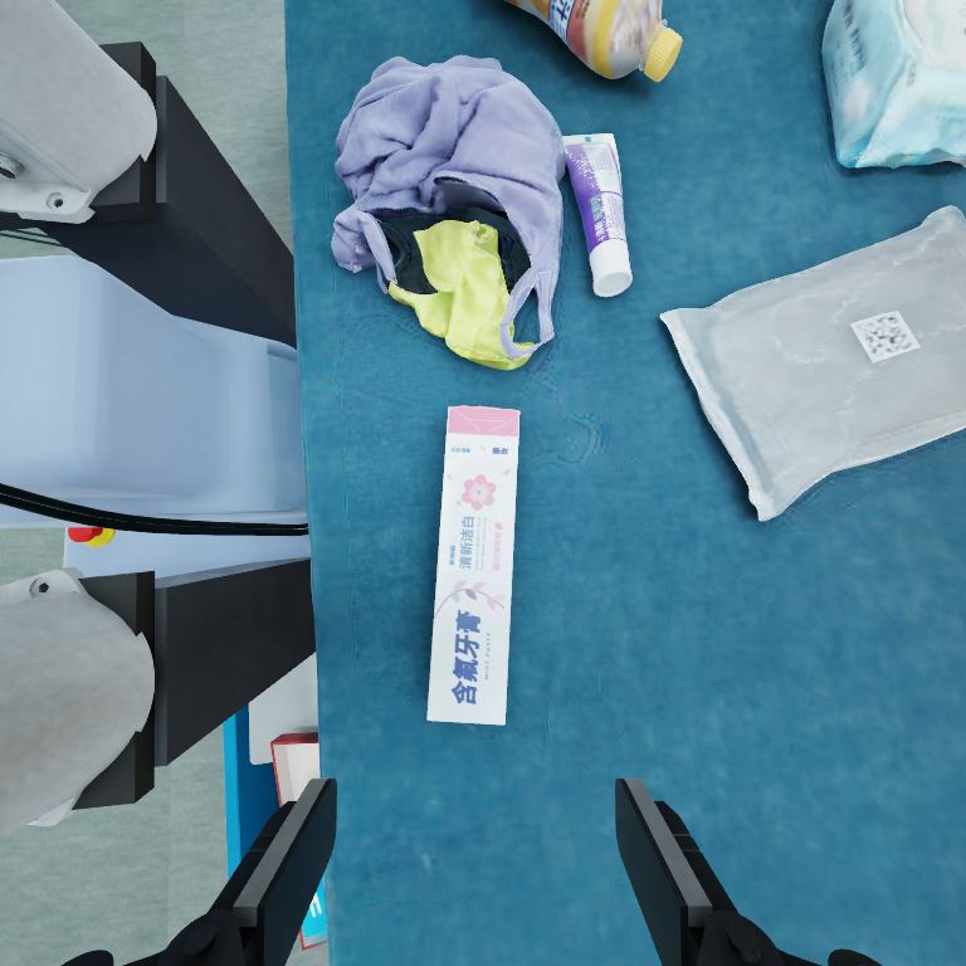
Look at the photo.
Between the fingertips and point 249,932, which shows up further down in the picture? In the picture, point 249,932 appears further down.
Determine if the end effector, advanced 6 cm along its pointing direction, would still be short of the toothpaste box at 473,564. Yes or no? yes
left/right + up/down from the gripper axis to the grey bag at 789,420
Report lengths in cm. In the gripper frame, pointing the fingers straight at the grey bag at 789,420 calls for a shift of 24.7 cm to the right and 15.5 cm up.
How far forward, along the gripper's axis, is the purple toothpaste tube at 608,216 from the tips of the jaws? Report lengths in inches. 7.2 in more.
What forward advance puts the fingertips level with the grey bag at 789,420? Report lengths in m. Looks like 0.170 m.
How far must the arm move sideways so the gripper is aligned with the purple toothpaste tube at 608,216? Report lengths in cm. Best guess: 10.9 cm to the right.
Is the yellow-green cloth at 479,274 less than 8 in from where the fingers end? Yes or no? no
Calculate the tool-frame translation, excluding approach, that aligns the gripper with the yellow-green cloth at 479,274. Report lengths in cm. Shift 0.1 cm to the left and 28.2 cm up.
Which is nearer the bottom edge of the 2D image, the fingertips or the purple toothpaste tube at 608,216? The fingertips are closer to the bottom edge than the purple toothpaste tube at 608,216.
